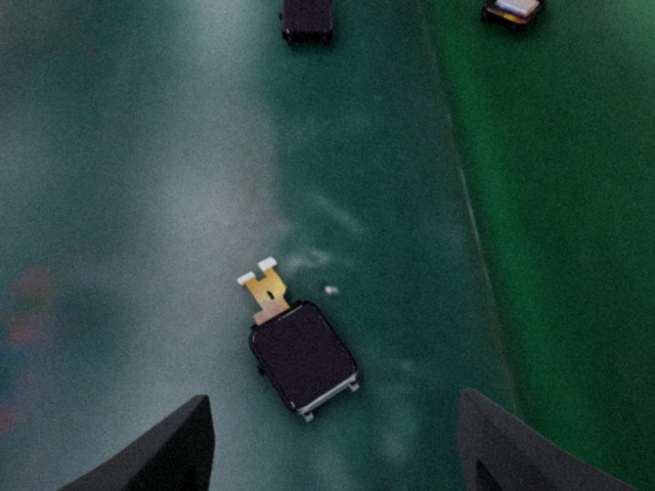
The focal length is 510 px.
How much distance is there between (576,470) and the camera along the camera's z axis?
71 millimetres

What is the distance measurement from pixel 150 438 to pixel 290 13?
34.6cm

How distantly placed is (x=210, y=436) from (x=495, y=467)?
2.34 inches

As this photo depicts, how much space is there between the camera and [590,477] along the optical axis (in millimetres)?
68

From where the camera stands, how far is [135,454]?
0.080m

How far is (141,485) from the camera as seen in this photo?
0.074 meters

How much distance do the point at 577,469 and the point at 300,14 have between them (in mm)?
361

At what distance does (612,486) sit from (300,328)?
178mm

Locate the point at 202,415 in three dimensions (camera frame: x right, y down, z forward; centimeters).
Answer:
(-2.6, 3.5, 10.4)

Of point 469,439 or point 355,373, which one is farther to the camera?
point 355,373

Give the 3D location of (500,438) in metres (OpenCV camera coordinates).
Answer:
(0.029, 0.032, 0.084)

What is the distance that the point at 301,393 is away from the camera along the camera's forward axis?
8.70 inches

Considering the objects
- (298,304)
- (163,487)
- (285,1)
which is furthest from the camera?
(285,1)

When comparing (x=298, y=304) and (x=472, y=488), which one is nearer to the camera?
(x=472, y=488)

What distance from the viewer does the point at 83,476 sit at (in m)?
0.073

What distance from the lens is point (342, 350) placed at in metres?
0.232

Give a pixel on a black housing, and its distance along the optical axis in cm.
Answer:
[351, 383], 22.6 cm

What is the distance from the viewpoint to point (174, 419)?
0.094 m
